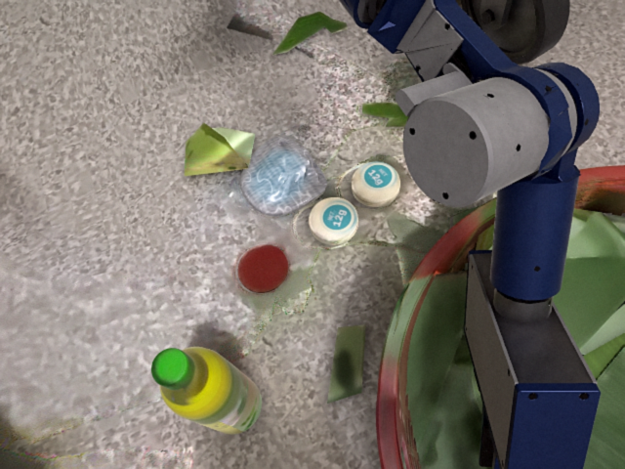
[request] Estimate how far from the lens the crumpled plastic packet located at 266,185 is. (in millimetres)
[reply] 778 mm
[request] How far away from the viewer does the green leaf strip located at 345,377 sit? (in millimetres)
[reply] 649 mm
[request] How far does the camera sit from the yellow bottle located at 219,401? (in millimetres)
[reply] 501 mm
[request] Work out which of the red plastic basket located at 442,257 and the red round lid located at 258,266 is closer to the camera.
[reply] the red plastic basket
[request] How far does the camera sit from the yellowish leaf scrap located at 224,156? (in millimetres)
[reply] 807 mm
